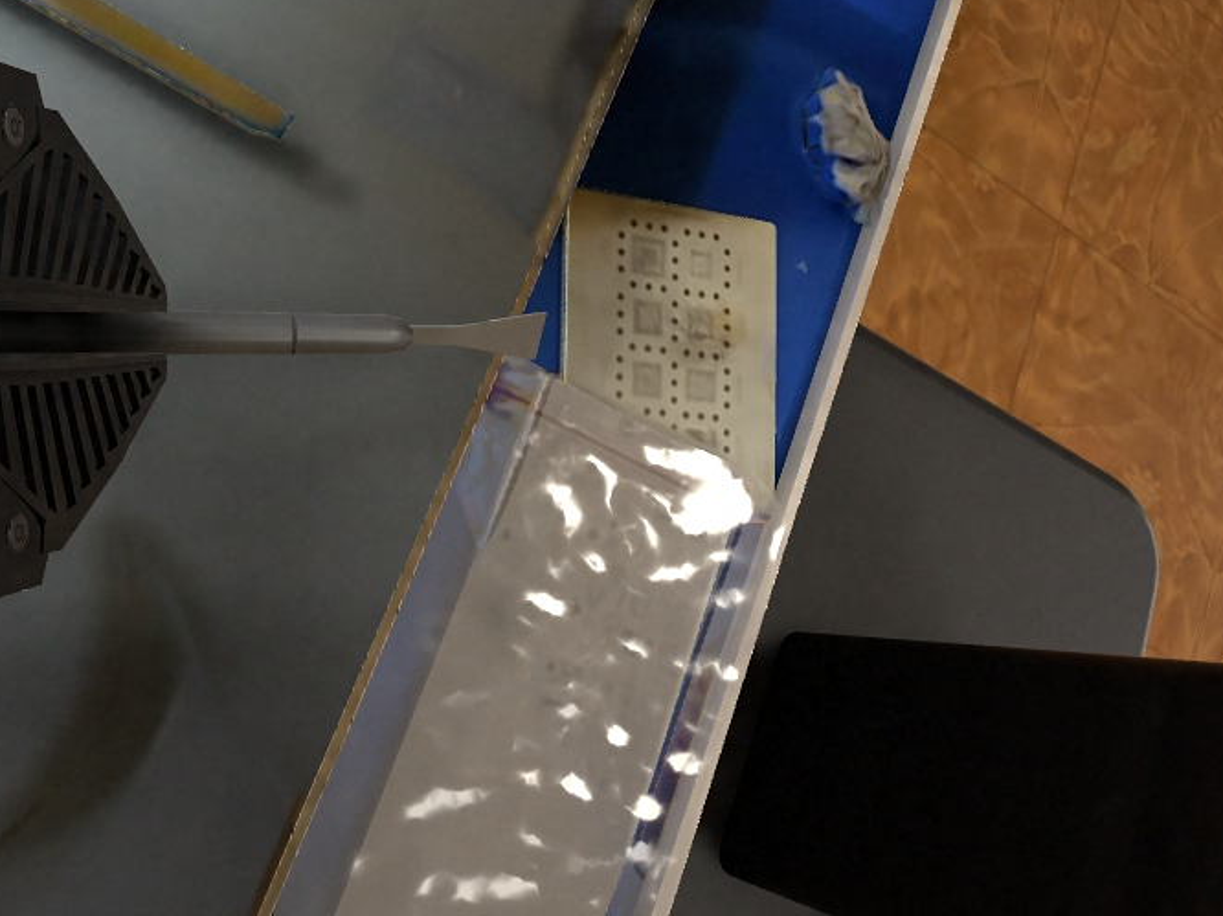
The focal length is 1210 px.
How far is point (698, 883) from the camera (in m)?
0.70
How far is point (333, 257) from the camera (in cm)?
26.5
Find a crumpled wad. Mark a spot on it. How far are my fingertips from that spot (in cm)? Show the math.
Where the fingertips would meet: pixel (82, 332), depth ≈ 19.8 cm
Crumpled wad: pixel (862, 160), depth ≈ 41.7 cm
Forward = object depth - fingertip depth = 41.7 - 19.8 = 21.9 cm
Right of the fingertips ≈ 17.4 cm
Down from the fingertips ≈ -6.9 cm
Total distance = sqrt(forward^2 + right^2 + down^2) = sqrt(21.9^2 + 17.4^2 + (-6.9)^2) = 28.8 cm
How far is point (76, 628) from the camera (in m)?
0.23
